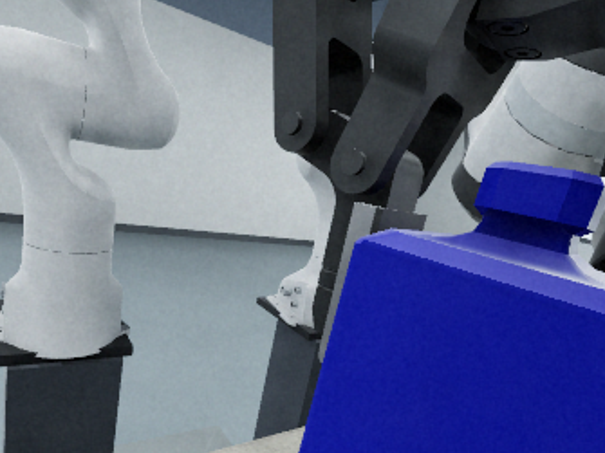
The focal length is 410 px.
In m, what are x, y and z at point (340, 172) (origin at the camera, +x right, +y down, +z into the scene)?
(0.007, -0.010, 0.087)

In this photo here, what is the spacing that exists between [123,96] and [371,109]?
49.9 centimetres

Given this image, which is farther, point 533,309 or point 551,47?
point 551,47

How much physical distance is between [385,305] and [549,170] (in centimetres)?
3.2

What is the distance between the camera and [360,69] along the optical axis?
108 millimetres

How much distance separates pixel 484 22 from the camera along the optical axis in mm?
75

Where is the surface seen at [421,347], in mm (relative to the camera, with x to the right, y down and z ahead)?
(18, 20, 65)

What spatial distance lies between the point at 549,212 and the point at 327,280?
0.145 feet

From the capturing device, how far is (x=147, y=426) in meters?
1.325

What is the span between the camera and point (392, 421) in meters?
0.067

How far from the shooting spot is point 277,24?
99 mm

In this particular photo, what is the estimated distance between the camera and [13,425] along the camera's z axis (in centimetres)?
47.5

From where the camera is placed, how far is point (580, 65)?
27.6cm

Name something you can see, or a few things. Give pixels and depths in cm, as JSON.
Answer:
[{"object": "blue rectangular block", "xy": [430, 452], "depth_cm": 6.3}]

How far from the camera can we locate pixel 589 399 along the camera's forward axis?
52 millimetres

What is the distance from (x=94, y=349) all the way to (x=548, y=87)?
567mm

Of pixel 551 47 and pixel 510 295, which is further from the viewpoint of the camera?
pixel 551 47
